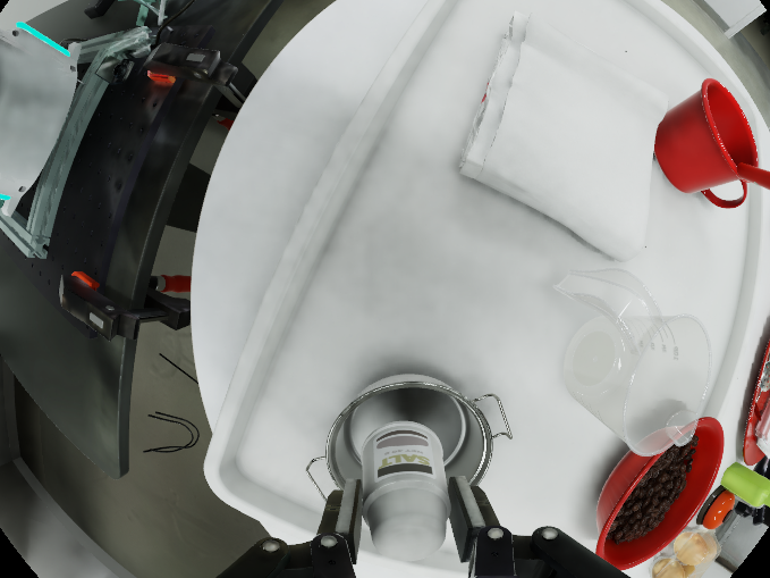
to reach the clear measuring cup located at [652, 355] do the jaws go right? Yes.
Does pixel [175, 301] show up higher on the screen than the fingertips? Yes.
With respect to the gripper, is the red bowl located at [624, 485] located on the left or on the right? Right.
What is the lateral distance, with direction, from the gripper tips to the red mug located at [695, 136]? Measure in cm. Right: 23.3 centimetres.
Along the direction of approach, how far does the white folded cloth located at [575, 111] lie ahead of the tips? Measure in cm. Around 5.4 centimetres.
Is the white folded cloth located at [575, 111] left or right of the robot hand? Right.
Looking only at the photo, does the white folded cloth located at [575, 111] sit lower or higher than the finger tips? Higher.
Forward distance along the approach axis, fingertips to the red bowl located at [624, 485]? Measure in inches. Around 1.4 inches.
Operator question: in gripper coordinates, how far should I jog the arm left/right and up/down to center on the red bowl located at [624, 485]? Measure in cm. Right: 17.5 centimetres and down: 6.3 centimetres.
